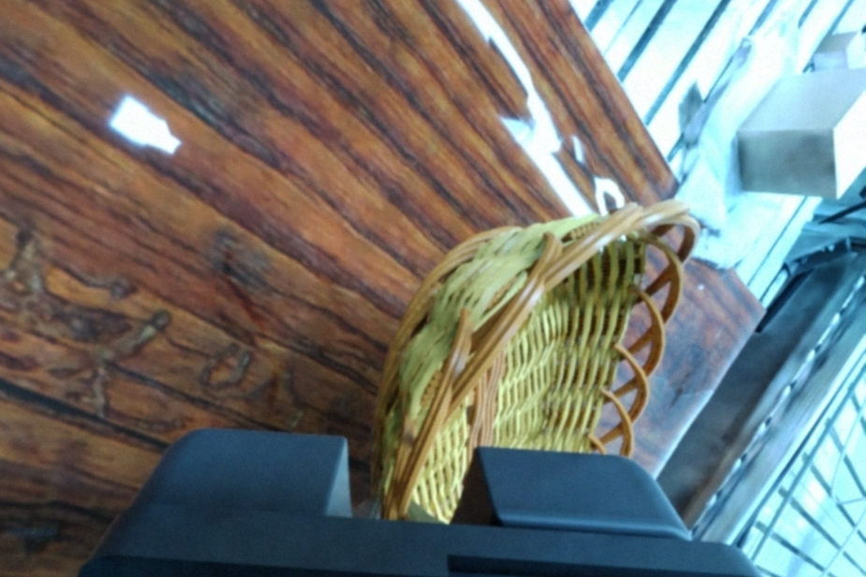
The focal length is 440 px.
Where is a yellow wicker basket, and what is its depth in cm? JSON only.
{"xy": [494, 300], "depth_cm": 11.0}
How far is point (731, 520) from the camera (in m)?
0.395
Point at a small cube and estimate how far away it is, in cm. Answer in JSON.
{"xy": [831, 54], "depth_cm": 33.5}
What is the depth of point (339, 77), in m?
0.187
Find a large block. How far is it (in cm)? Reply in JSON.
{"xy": [780, 154], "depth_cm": 30.9}
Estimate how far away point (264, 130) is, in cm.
18.0
